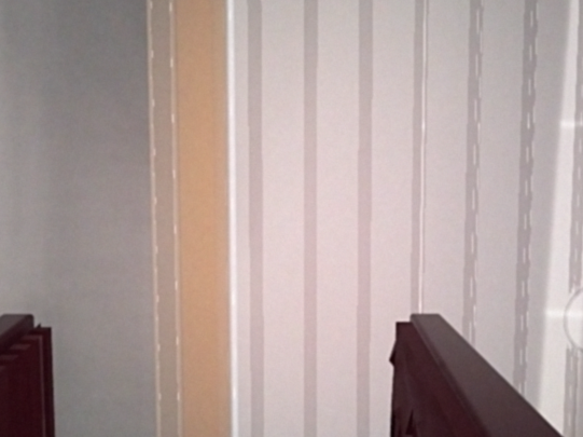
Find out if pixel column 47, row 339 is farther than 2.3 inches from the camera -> yep
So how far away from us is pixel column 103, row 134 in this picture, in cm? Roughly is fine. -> 15 centimeters
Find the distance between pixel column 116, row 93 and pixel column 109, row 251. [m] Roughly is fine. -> 0.03 meters
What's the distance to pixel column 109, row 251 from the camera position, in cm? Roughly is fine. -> 15 centimeters
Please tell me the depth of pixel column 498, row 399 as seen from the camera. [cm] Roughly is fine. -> 7 centimeters
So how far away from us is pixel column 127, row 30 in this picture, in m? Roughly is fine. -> 0.15 meters
